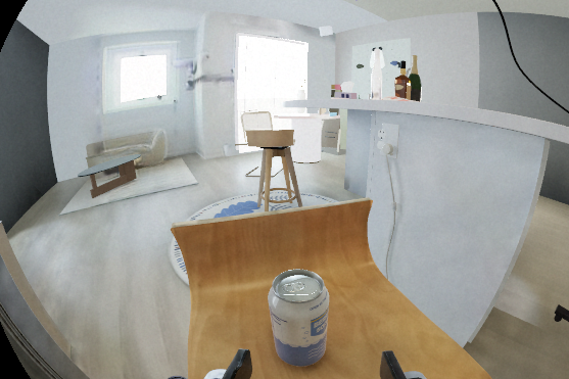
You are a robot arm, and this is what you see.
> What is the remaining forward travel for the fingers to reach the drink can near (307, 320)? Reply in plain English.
The gripper's remaining advance to be level with the drink can near (307, 320) is 7.1cm.
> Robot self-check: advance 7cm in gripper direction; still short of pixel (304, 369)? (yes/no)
Yes.
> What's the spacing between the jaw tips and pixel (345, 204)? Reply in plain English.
The distance from the fingertips to pixel (345, 204) is 30.0cm.
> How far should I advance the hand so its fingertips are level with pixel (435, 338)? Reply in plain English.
The approach depth from the fingertips to pixel (435, 338) is about 12.8cm.
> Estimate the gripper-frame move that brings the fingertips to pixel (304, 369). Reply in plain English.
Measured from the fingertips in gripper coordinates, pixel (304, 369) lies 1.6cm to the left, 10.1cm down and 10.6cm forward.
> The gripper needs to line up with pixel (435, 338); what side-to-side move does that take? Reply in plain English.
The lateral move that lines the hand up with pixel (435, 338) is 16.4cm to the right.
